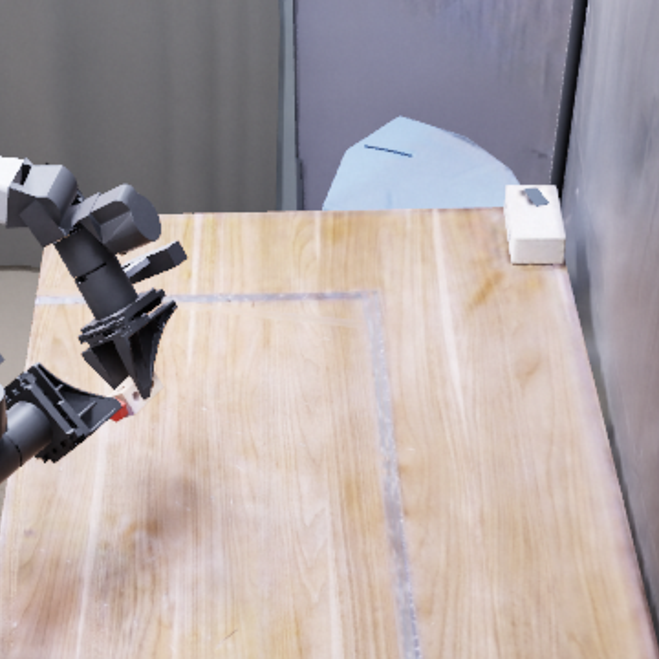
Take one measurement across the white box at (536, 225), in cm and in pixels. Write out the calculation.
Real size ≈ 8.1 cm
Endpoints: (505, 225), (563, 225)
Apparent size = 563 − 505 = 58 px
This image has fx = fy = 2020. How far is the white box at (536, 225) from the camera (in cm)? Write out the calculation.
Distance from the camera = focal length × real size ÷ apparent size = 2020 × 8.1 ÷ 58 = 282.1 cm
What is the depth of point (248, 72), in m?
4.12
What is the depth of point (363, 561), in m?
2.34
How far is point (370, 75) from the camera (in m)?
4.16
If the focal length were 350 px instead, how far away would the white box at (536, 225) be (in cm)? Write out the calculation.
Distance from the camera = focal length × real size ÷ apparent size = 350 × 8.1 ÷ 58 = 48.9 cm
